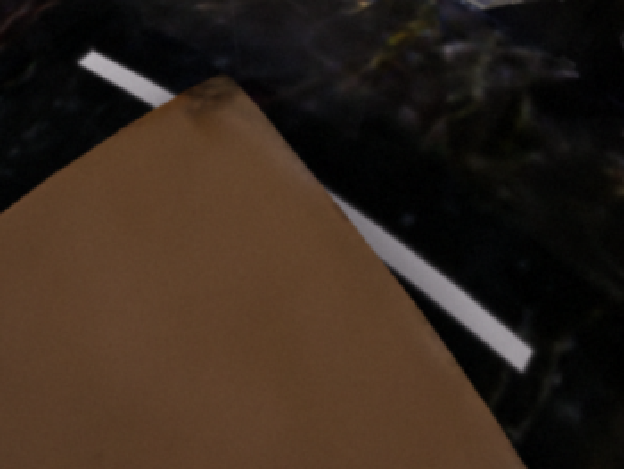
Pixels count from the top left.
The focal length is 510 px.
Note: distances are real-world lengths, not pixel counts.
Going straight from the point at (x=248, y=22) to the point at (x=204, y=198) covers 10 cm.
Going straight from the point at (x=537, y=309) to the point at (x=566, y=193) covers 5 cm.
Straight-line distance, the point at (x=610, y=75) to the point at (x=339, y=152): 14 cm.
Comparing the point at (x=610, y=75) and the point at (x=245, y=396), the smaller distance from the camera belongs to the point at (x=245, y=396).
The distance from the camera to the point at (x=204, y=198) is 17 cm.
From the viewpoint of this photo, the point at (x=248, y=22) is 22 cm away.
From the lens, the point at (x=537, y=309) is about 17 cm away.
